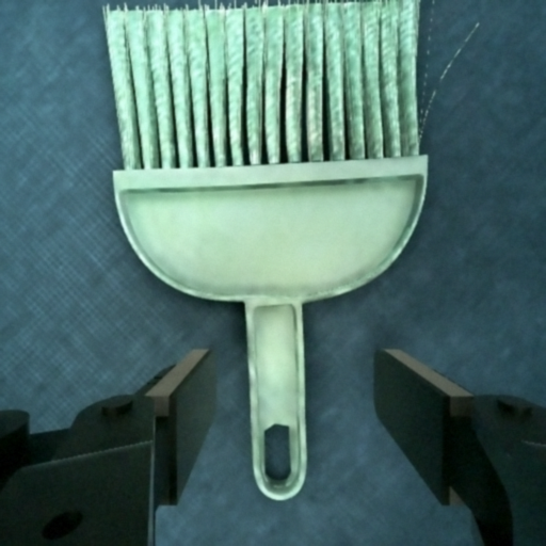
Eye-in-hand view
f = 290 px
Question: I'd like the distance from the camera to point <542, 119>. Round it.
Answer: about 12 cm

Question: How far from the camera would you say the light green dustpan brush at <226, 240> is? Round it.
Answer: about 11 cm

Question: what is distance of point <369, 172> to the camera
Round it.
Answer: about 11 cm

Question: depth from camera for point <536, 454>
Round it.
Answer: about 3 cm

Question: how far away is point <15, 54> from the camera in this shot
Round it.
Answer: about 12 cm

